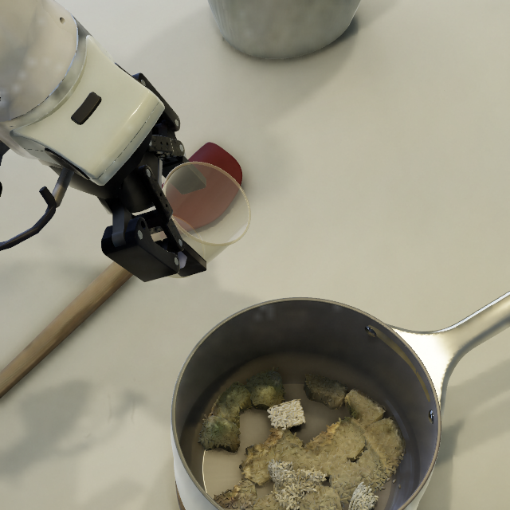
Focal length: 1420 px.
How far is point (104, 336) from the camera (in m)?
1.209
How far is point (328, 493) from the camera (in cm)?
111.6
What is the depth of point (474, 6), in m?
1.419
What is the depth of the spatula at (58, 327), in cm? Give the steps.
True span ≈ 1.8 cm
Edges: (52, 321), (67, 336)
Span in the image = sqrt((67 - 52)^2 + (336 - 321)^2) = 21 px
Depth = focal length * true span / span in the image = 1420 * 1.8 / 21 = 121.7 cm
